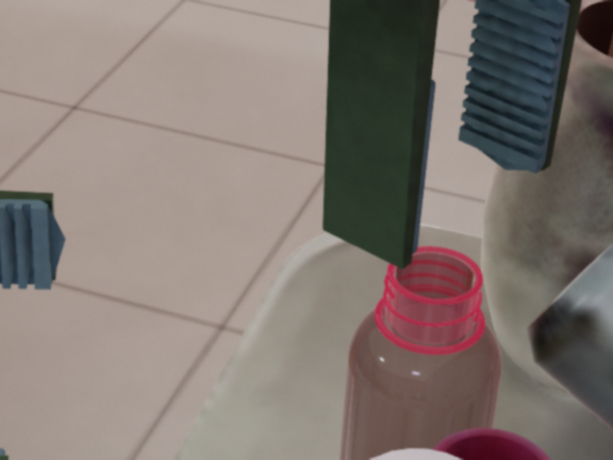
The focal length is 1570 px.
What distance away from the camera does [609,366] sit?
279 millimetres

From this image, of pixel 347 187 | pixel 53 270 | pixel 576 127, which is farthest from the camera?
pixel 576 127

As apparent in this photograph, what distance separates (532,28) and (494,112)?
0.03m

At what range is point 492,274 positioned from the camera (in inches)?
19.96

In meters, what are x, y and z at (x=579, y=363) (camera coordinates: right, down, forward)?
(0.049, 0.024, 0.282)

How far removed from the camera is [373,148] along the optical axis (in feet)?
1.15

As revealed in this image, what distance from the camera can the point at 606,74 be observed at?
0.44 meters

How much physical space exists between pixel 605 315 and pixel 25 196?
0.16 m

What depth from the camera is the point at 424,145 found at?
34.7 centimetres

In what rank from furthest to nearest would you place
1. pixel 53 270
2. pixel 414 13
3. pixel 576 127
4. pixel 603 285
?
1. pixel 576 127
2. pixel 53 270
3. pixel 414 13
4. pixel 603 285

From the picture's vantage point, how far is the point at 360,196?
1.184 ft

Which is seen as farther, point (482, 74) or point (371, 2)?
point (482, 74)

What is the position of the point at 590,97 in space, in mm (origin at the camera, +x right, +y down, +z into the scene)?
(81, -38, 448)

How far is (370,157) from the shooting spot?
1.157 feet

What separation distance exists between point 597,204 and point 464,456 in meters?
0.09

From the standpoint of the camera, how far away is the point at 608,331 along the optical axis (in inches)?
10.96

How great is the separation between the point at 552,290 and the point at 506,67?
105 mm

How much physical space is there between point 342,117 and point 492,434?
0.11 meters

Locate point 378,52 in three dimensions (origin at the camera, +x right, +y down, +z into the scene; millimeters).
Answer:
(15, -38, 337)

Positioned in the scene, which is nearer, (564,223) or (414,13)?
(414,13)

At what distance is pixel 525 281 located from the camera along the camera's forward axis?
19.08 inches

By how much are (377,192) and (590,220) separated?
0.12 m

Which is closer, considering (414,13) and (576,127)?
(414,13)
